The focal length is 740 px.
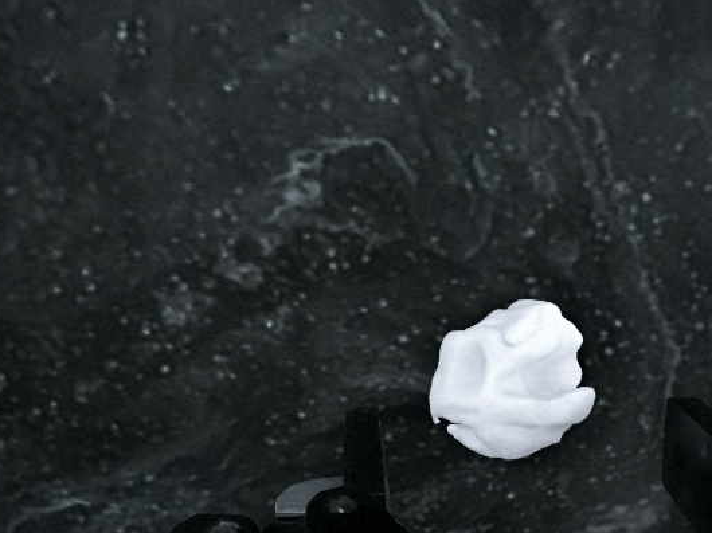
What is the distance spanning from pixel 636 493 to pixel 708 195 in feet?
0.268

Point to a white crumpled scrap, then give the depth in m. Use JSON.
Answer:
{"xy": [508, 361], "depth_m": 0.167}

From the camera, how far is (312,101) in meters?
0.164

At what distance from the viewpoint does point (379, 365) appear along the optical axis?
184 millimetres

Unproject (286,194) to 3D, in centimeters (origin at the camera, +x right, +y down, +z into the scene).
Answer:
(-1.6, -1.7, 17.1)

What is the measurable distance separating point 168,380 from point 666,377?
126 mm

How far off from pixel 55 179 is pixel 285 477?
0.093 metres

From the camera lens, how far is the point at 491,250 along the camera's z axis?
0.575 ft

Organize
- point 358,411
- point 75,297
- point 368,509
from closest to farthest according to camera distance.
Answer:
point 368,509, point 358,411, point 75,297

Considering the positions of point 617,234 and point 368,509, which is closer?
point 368,509

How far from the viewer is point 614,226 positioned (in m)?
0.174

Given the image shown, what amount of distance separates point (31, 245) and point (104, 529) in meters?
0.080

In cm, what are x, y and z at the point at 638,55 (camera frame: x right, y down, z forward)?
(6.2, -4.6, 16.2)

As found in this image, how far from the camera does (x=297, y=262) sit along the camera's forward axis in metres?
0.176

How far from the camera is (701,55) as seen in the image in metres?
0.162

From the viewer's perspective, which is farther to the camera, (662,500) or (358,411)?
(662,500)

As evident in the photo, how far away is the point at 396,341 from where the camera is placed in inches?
7.18

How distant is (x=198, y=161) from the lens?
168mm
